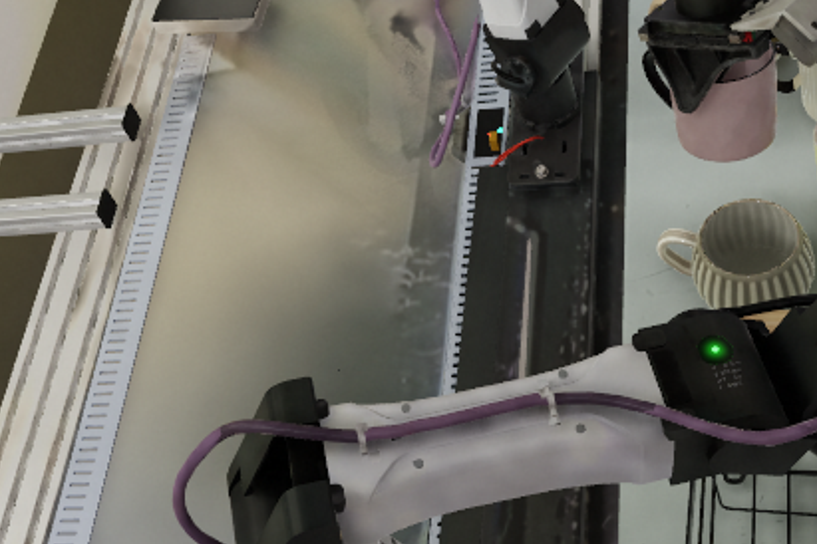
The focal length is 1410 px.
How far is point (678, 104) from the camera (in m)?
1.164
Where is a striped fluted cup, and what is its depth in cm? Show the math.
Pixel: (764, 257)
Edge pixels: (672, 266), (808, 239)
Apparent size = √((808 - 672)² + (266 - 239)²) = 139 px
True size ≈ 12.6 cm
Distance = focal length · true size / apparent size = 1410 · 12.6 / 139 = 127.8 cm
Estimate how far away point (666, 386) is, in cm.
73.5
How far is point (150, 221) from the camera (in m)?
1.497
